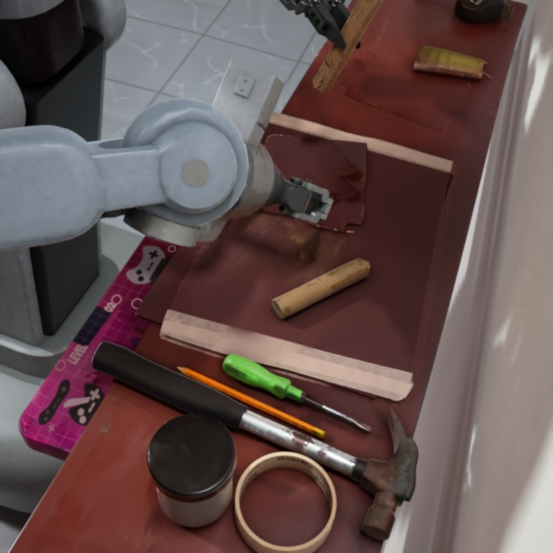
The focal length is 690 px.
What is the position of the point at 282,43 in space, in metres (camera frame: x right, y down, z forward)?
(0.021, -0.796, 2.354)

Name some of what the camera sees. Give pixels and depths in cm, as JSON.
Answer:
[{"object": "orange pencil", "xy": [302, 426], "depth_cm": 66.4}, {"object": "light wooden dowel", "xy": [329, 74], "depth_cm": 81.4}, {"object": "beige masking tape roll", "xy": [321, 475], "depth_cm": 61.8}, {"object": "curled yellow sandpaper", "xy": [440, 65], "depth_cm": 106.0}, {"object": "green screwdriver", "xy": [233, 368], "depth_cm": 68.6}]

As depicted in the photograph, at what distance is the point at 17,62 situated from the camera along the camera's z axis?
0.73 m

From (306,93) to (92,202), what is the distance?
2.066ft

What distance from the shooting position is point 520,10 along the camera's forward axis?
122.8 centimetres

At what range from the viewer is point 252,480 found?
2.078ft

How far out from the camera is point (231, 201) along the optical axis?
1.664 ft

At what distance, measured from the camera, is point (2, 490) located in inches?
44.82

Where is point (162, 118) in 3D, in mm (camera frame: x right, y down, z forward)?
(-79, -109, 475)

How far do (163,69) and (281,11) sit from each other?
1.788 feet

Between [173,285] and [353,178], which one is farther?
[353,178]

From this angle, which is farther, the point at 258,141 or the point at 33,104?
the point at 33,104

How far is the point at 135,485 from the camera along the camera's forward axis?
625 millimetres

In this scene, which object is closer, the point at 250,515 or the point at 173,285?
the point at 250,515

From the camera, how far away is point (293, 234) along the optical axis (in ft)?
2.71

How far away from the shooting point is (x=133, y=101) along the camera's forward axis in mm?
2104

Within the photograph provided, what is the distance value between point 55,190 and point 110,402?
29.4 centimetres

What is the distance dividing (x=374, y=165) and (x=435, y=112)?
0.17 m
